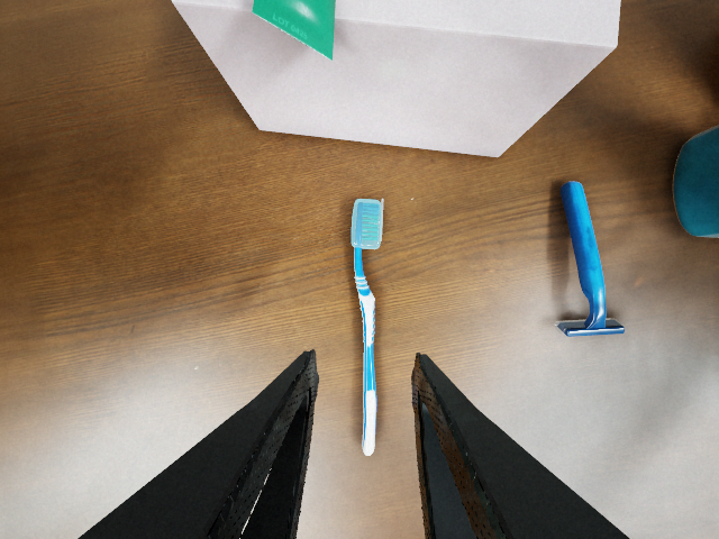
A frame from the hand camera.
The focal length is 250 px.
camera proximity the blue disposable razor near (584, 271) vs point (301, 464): Point (301, 464)
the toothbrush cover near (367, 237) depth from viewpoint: 180 millimetres
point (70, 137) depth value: 205 millimetres
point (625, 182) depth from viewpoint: 194 millimetres
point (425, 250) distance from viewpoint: 194 millimetres
